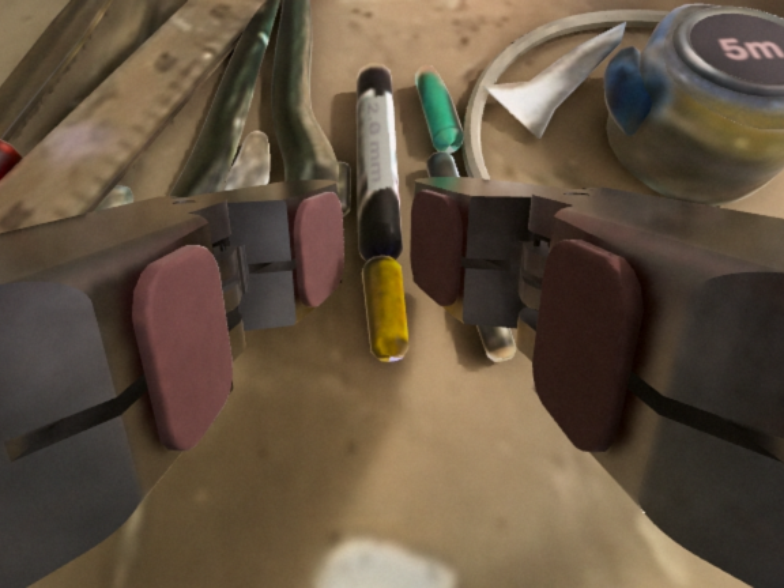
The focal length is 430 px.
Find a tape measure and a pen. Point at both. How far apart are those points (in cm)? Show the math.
Tape measure: at (701, 63), depth ≈ 16.4 cm
Pen: at (441, 125), depth ≈ 18.9 cm
Offset across the image ≈ 9.5 cm
Depth offset = 18.9 - 16.4 = 2.5 cm
Total distance = √(offset across the image² + depth offset²) = √(9.5² + 2.5²) = 9.8 cm
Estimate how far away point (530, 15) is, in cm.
24.5
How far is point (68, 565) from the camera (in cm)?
12.9
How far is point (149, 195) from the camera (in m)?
0.193
